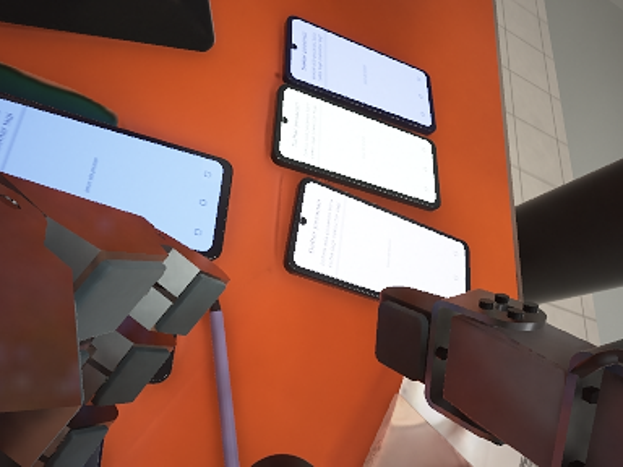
Nearer to camera: the point at x=472, y=367, or the point at x=479, y=443? -> The point at x=472, y=367
Need depth of the point at x=484, y=362 from the camera. A rough figure will do. Write numbers in words. -> Twelve centimetres
what is distance of the point at x=583, y=232 to the camera
A rough figure will do. Write numbers in words. -> Fifty-five centimetres
Please report the distance between the lens and the point at x=104, y=114. A rough figure will do. Write numbers in words. -> Twenty-eight centimetres
At what distance from the camera does the point at x=370, y=278 appear? A rough figure will do. Write numbers in words. -> Thirty-three centimetres
What distance separates the point at x=542, y=453 from the camera? A rough figure will do. Write numbers in words. -> Ten centimetres
how far apart the point at x=104, y=114 and the point at x=472, y=367
A rough figure will do. Write numbers in words. -> Twenty-seven centimetres
